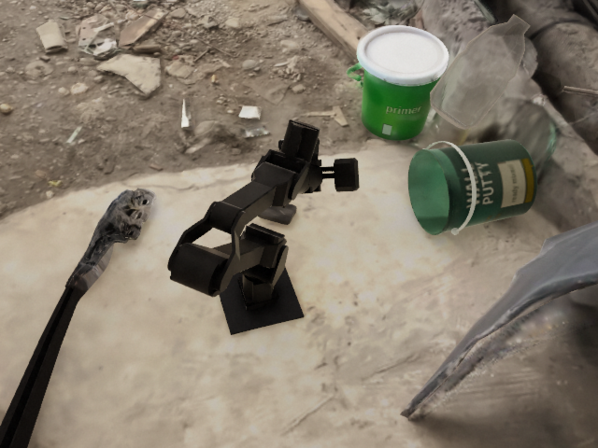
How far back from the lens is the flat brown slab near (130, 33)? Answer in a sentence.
The flat brown slab near (130, 33) sits about 1.93 meters away.
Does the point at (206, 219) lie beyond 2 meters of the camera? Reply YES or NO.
NO
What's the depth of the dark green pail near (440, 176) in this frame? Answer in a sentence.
The camera is 1.44 meters from the dark green pail near (440, 176).
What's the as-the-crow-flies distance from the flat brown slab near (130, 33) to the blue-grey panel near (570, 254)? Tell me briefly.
Just about 1.46 meters.
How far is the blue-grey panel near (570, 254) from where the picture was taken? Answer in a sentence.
Its depth is about 0.93 meters.
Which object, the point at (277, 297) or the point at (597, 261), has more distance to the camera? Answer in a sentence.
The farther one is the point at (277, 297).
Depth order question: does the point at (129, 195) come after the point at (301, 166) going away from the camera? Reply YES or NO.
YES
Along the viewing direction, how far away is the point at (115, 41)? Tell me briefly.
Roughly 1.90 meters.
